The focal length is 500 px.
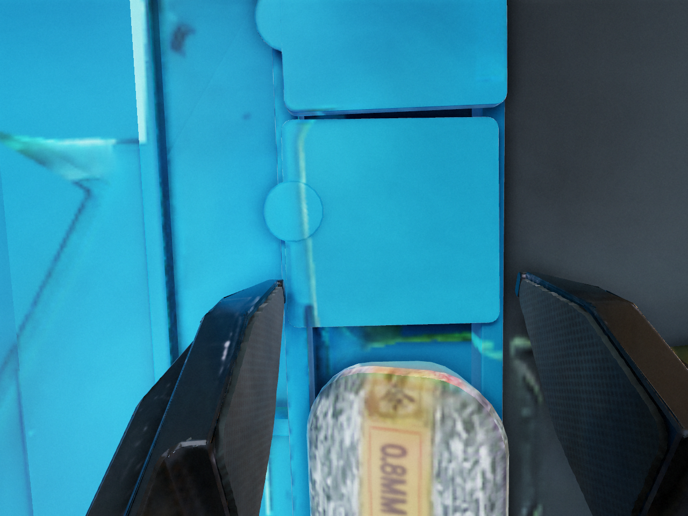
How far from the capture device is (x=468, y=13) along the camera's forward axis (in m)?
0.11

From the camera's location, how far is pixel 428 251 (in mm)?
115

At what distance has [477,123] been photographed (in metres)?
0.11

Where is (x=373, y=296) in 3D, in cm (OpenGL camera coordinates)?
(0.7, -0.9, -11.6)

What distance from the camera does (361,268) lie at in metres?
0.12

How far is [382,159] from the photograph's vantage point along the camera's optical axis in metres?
0.11

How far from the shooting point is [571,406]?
85mm

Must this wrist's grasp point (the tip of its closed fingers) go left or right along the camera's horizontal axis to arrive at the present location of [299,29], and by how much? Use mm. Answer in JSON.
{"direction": "left", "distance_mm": 22}

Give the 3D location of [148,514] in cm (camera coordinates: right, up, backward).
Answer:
(-2.1, -2.8, -5.4)

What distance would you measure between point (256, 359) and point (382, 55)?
0.227 ft

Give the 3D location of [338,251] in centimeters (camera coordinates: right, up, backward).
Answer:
(-0.1, 0.1, -11.5)

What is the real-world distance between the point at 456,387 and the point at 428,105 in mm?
60

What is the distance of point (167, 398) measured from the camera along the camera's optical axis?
0.246 ft

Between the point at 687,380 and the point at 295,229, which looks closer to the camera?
the point at 687,380

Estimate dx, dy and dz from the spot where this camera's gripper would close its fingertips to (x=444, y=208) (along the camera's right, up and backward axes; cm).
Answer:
(1.0, 1.7, -0.2)

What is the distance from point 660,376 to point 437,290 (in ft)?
0.18

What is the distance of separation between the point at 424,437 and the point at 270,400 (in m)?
0.03

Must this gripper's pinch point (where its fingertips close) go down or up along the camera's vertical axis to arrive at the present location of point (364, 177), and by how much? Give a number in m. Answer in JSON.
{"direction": "up", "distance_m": 0.024}

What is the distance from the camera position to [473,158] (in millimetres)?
112

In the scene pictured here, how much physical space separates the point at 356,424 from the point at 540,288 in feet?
0.16

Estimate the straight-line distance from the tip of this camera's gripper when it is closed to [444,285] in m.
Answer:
0.01

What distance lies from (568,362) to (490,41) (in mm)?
68

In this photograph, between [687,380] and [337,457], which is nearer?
[687,380]

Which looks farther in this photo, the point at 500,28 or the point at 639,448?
the point at 500,28

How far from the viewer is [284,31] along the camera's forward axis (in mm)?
107
